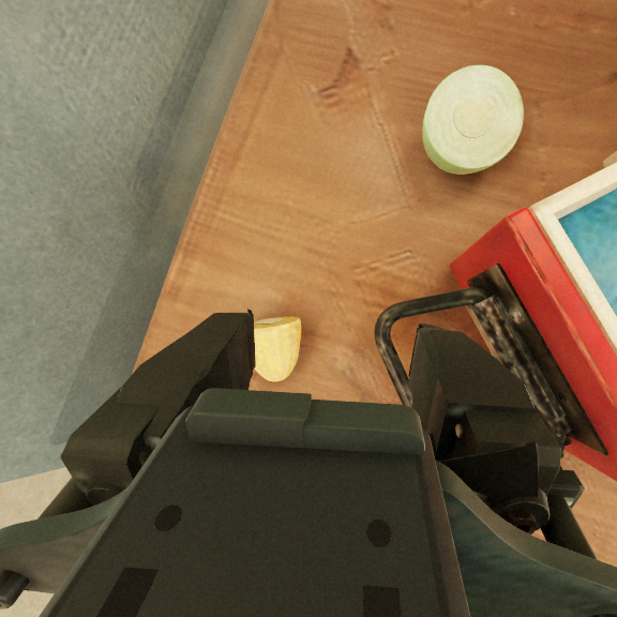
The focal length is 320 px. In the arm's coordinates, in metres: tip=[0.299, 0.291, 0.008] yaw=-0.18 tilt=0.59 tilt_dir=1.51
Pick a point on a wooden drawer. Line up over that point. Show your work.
Wooden drawer: at (500, 290)
Going straight down, the gripper lands at: (351, 338)
Offset right in the picture ≈ 0.069 m
Offset up in the picture ≈ 0.022 m
Picture right, in the arm's axes = (cos(yaw), sin(yaw)) = (cos(-0.18), sin(-0.18)) = (0.984, -0.179)
Picture up, in the arm's axes = (-sin(yaw), cos(yaw)) = (0.179, 0.984)
Move = offset right × picture right + offset up × picture up = 0.069 × (0.984, -0.179) + 0.022 × (0.179, 0.984) = (0.072, 0.009) m
Goal = tip + move = (0.299, 0.291) + (0.072, 0.009) = (0.371, 0.300) m
Distance to move = √(0.072² + 0.009²) = 0.073 m
Already lined up (within 0.02 m)? 0.073 ≥ 0.02, so no
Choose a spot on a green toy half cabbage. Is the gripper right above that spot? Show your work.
Green toy half cabbage: at (454, 121)
Going straight down, the gripper lands at: (351, 338)
Offset right in the picture ≈ 0.057 m
Offset up in the picture ≈ 0.114 m
Picture right, in the arm's axes = (cos(yaw), sin(yaw)) = (cos(-0.18), sin(-0.18)) = (0.984, -0.179)
Picture up, in the arm's axes = (-sin(yaw), cos(yaw)) = (0.179, 0.984)
Move = offset right × picture right + offset up × picture up = 0.057 × (0.984, -0.179) + 0.114 × (0.179, 0.984) = (0.076, 0.102) m
Goal = tip + move = (0.299, 0.291) + (0.076, 0.102) = (0.375, 0.393) m
Distance to move = √(0.076² + 0.102²) = 0.127 m
Lined up (within 0.02 m)? 0.127 ≥ 0.02, so no
